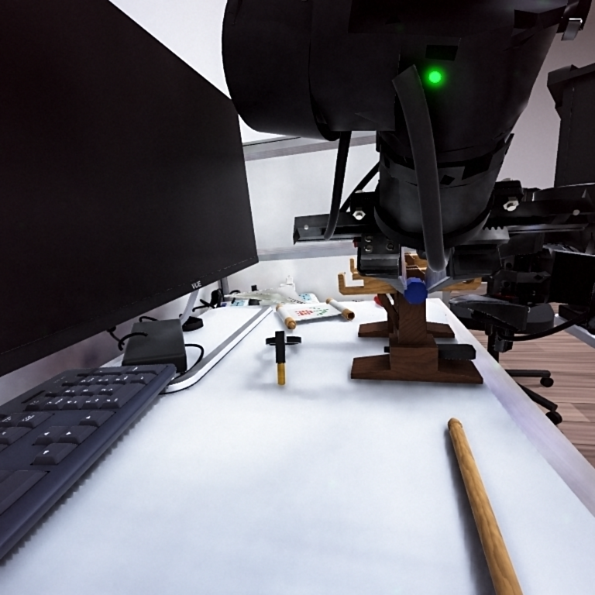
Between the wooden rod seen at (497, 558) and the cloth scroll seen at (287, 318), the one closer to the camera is the wooden rod.
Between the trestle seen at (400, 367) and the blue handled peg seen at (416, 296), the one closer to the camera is the blue handled peg.
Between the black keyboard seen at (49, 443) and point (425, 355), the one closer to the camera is the black keyboard seen at (49, 443).
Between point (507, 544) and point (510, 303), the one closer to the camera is point (507, 544).
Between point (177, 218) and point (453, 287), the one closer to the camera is point (453, 287).
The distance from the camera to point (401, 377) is 0.324 m.
